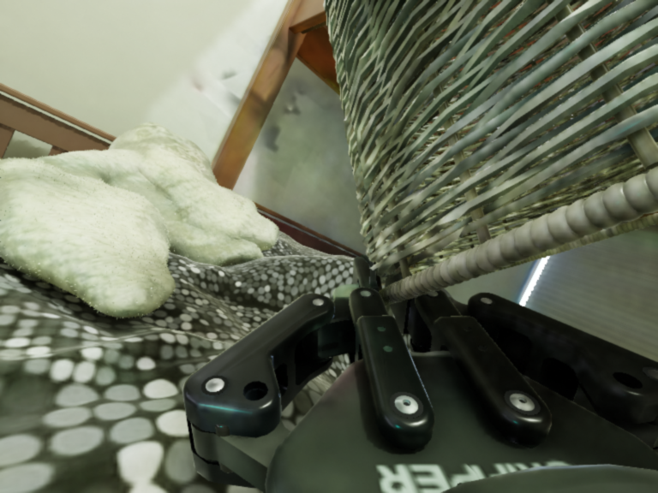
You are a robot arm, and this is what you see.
Going straight from the cream fleece blanket seen at (51, 218) to the wicker basket seen at (369, 38) covers 33.6cm.
Measured from the camera, the cream fleece blanket seen at (51, 218) sits behind point (308, 461) by 25.1cm.
Going straight from point (246, 230) to point (493, 217) covers 55.5cm.
